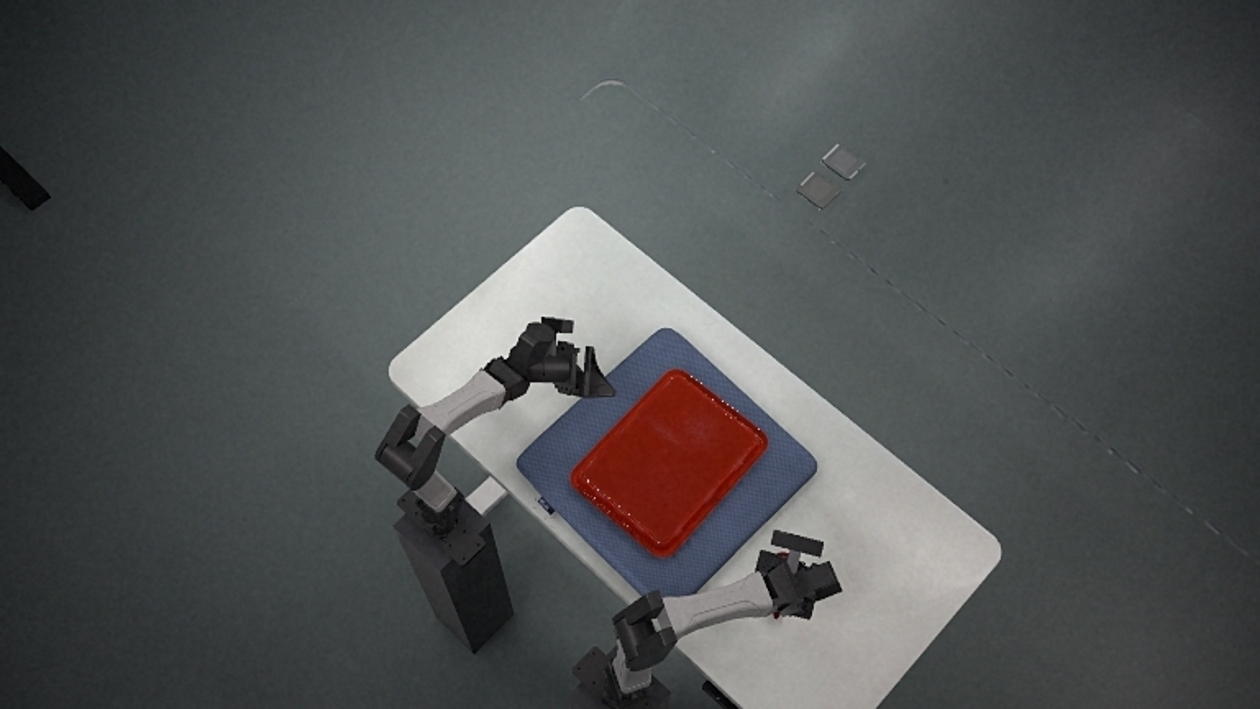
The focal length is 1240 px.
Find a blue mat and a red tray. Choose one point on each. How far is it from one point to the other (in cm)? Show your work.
Blue mat: at (584, 424), depth ≈ 254.4 cm
Red tray: at (681, 468), depth ≈ 246.9 cm
Difference across the image ≈ 21.2 cm
Depth difference = 254.4 - 246.9 = 7.5 cm
Total distance = sqrt(difference across the image^2 + depth difference^2) = sqrt(21.2^2 + 7.5^2) = 22.5 cm
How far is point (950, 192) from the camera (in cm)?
375.5
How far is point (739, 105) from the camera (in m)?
3.899
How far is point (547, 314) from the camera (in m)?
2.702
